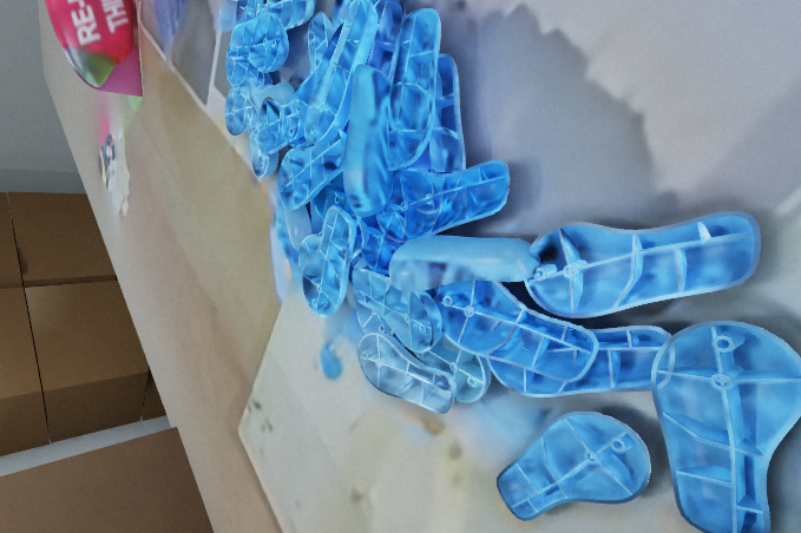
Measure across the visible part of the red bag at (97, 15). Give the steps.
Real size: about 11.5 cm
Opposite edges: (52, 25), (136, 8)
Size in the image = sqrt((136 - 52)^2 + (25 - 8)^2) = 86 px
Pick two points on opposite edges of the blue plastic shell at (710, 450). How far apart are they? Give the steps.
Real size: about 7.2 cm
Opposite edges: (690, 523), (747, 323)
Size in the image = sqrt((747 - 690)^2 + (523 - 323)^2) = 208 px
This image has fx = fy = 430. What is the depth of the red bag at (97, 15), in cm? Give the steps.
Distance from the camera = focal length * real size / size in the image = 430 * 11.5 / 86 = 57.5 cm
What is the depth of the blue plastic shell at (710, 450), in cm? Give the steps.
Distance from the camera = focal length * real size / size in the image = 430 * 7.2 / 208 = 14.9 cm
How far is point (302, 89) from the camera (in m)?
0.27
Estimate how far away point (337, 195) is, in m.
0.26
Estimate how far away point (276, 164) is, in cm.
34.9
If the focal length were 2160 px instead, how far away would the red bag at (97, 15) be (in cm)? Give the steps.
Distance from the camera = focal length * real size / size in the image = 2160 * 11.5 / 86 = 288.8 cm
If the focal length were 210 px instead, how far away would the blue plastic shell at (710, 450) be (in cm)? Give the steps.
Distance from the camera = focal length * real size / size in the image = 210 * 7.2 / 208 = 7.3 cm
